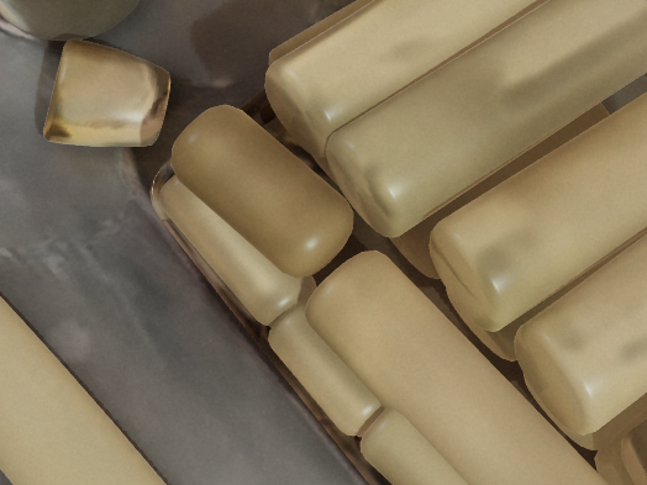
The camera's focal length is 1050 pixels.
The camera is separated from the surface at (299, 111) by 0.486 m.
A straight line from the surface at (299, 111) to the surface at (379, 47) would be 0.047 m long.
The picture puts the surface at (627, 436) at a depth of 0.443 m.
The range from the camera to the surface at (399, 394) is 0.471 m.
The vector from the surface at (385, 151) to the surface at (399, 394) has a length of 0.108 m.
